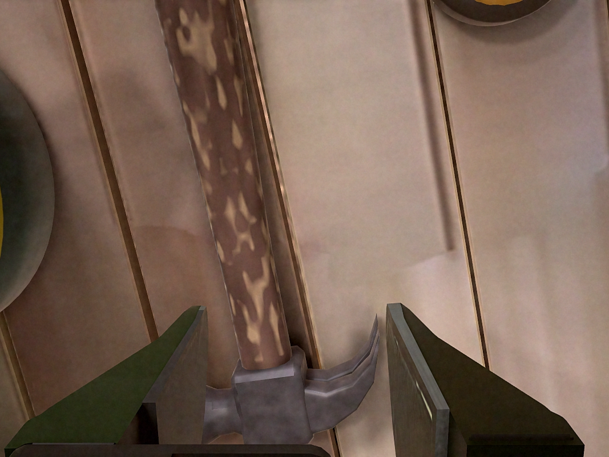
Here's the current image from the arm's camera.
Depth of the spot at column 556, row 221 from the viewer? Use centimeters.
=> About 30.7 cm from the camera.
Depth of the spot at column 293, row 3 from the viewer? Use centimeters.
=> About 29.4 cm from the camera.
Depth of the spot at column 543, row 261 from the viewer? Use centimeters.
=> About 31.2 cm from the camera.
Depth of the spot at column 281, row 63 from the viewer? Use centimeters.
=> About 30.0 cm from the camera.
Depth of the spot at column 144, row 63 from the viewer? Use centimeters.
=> About 30.4 cm from the camera.
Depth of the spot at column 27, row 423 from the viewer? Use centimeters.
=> About 12.9 cm from the camera.
